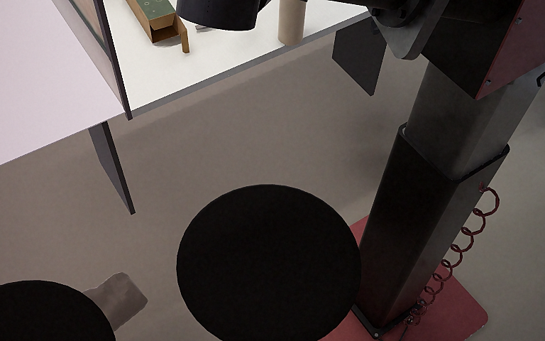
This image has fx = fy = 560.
Say the depth of the beige bottle located at [296, 15]. (in cm) Round it. Tell me briefly. Answer: Its depth is about 117 cm.
Tell me how far into the scene the black round disc located at [306, 263] sits, measured from the camera. (in cm) Round it. Tell me briefly. Answer: That's 126 cm.
Of the surface at [208, 16] and the surface at [304, 204], which sits deeper in the scene? Tell me briefly. Answer: It's the surface at [304, 204].
